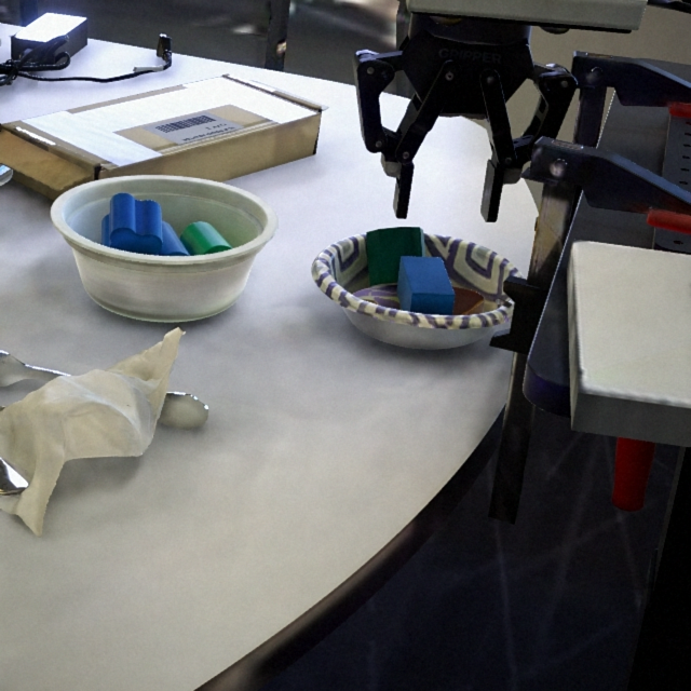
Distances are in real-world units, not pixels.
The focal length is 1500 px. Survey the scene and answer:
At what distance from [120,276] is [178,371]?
0.081m

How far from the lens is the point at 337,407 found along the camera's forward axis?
931 mm

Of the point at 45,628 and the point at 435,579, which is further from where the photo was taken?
the point at 435,579

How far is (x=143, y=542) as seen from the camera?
783 mm

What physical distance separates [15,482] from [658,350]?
1.190ft

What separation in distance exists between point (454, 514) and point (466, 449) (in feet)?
4.416

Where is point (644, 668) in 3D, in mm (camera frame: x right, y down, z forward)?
(201, 217, 1009)

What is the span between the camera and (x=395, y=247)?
1047 millimetres

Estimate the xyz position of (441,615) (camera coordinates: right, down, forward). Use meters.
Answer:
(0.127, 0.361, 2.000)

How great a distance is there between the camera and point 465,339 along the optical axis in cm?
100.4

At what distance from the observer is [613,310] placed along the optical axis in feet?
2.266

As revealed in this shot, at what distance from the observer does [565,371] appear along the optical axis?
2.200 feet

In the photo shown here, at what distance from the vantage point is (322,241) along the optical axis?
117.0 centimetres

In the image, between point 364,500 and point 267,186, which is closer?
point 364,500

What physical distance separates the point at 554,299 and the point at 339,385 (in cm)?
24.5

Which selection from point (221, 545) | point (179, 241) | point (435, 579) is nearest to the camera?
point (221, 545)

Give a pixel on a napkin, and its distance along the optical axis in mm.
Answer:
(71, 419), 790 mm

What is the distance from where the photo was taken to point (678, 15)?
2.487 m
